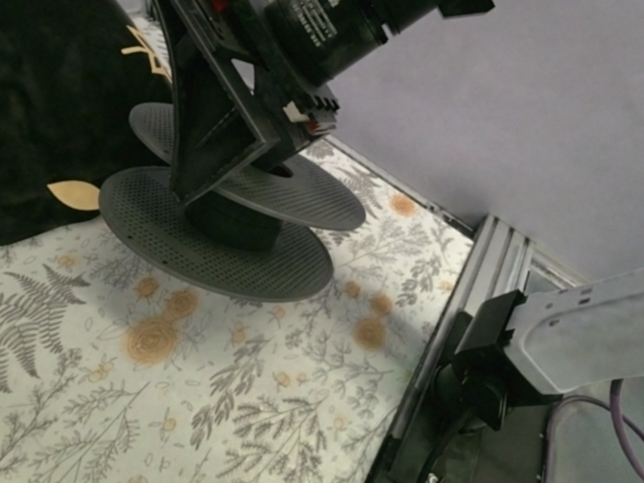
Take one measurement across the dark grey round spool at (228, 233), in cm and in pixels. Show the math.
Physical span ≈ 16.5 cm
Edge pixels: (122, 242), (363, 222)
Span in pixels = √((363 - 122)² + (242 - 222)²) = 242 px
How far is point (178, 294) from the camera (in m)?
0.395
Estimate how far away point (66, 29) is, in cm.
35.3
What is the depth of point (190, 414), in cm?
33.3
